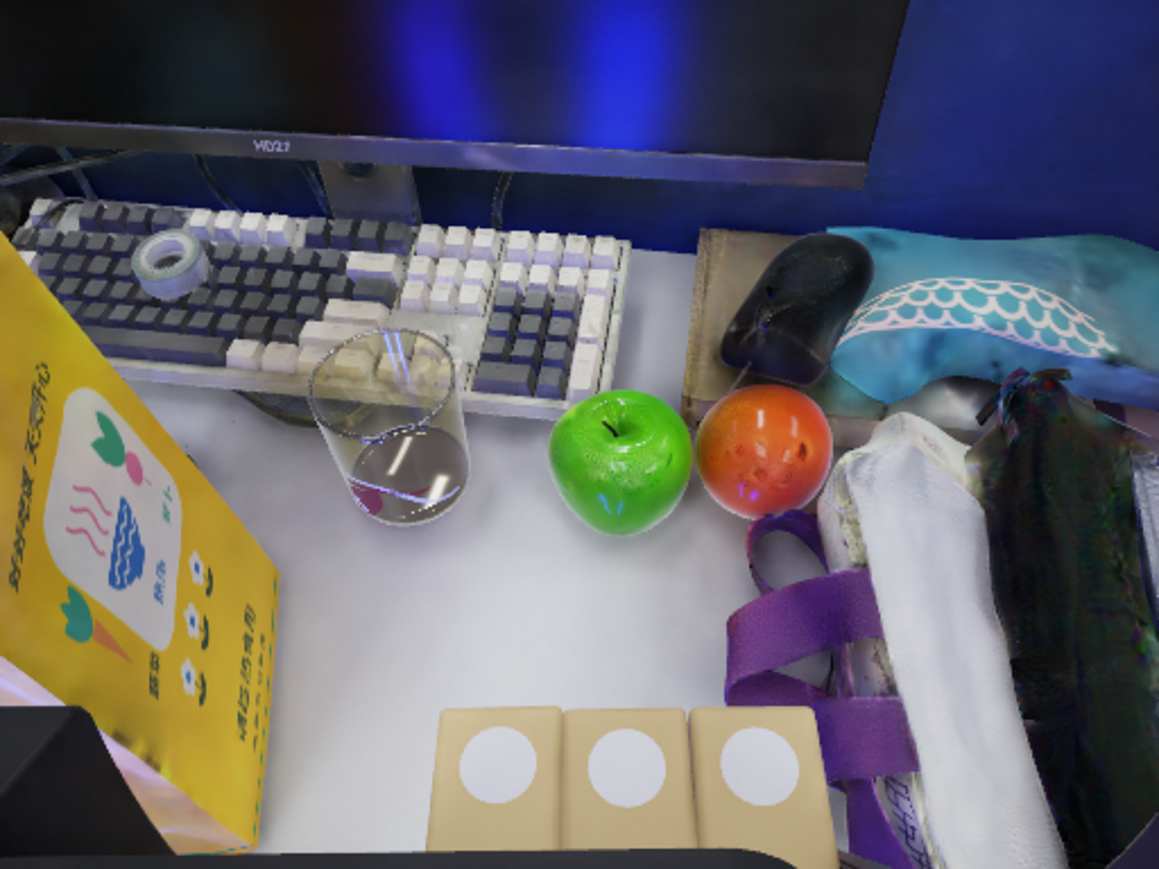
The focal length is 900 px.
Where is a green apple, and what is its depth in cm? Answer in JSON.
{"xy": [644, 469], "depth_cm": 46.7}
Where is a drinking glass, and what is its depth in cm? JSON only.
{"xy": [415, 465], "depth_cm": 47.8}
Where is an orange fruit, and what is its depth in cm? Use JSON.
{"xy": [786, 449], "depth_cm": 46.0}
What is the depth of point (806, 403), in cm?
47.7
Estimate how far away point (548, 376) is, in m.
0.534
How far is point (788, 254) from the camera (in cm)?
53.4
